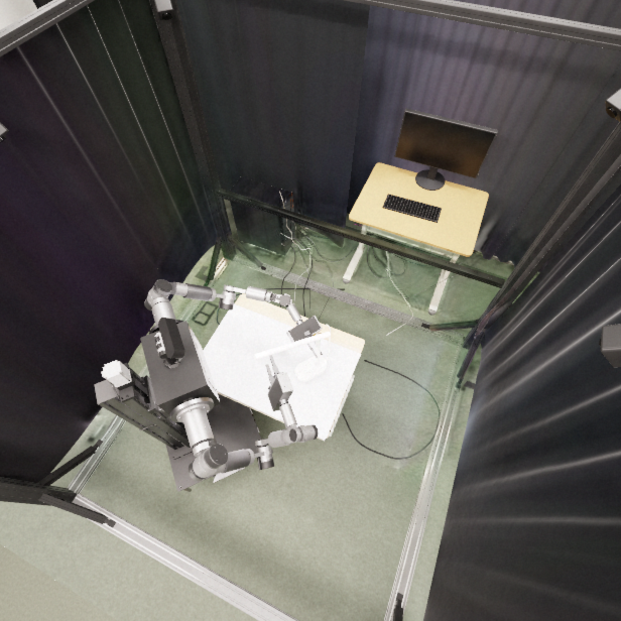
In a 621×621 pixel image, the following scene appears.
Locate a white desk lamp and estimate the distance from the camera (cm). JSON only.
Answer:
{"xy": [315, 364], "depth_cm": 194.9}

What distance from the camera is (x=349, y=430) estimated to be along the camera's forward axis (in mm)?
2435

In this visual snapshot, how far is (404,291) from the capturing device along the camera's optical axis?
2.990 meters

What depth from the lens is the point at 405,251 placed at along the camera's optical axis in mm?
2244

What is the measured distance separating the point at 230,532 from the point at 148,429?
90.7 centimetres

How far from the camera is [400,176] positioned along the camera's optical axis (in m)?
2.583

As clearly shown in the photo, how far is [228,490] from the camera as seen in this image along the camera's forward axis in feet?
7.395

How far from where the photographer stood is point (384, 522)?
85.43 inches

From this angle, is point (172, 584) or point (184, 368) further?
point (172, 584)

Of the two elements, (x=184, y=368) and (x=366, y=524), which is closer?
(x=184, y=368)

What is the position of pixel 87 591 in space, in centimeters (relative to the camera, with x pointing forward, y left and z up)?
(200.0, 121.2, -152.6)

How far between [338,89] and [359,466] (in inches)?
88.12

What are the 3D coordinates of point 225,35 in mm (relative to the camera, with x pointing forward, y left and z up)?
(2118, 485, 1565)

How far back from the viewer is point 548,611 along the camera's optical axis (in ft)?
3.116

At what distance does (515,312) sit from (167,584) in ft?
8.028

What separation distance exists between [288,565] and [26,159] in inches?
90.71

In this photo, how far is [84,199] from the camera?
1678 mm

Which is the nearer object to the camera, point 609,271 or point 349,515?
point 609,271
